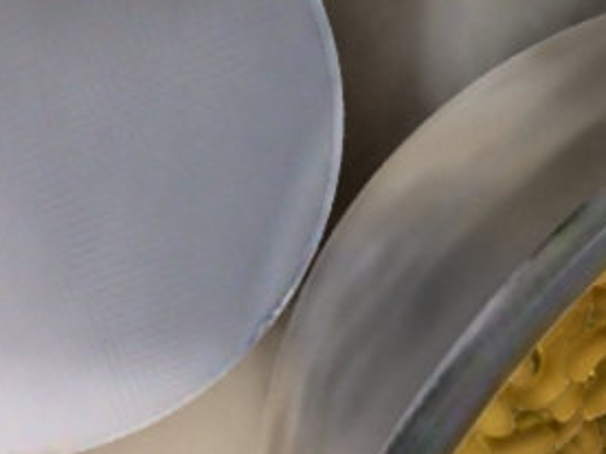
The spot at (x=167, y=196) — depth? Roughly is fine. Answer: 20 centimeters
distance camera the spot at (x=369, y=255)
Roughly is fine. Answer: 18 centimeters
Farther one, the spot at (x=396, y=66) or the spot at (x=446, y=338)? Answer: the spot at (x=396, y=66)
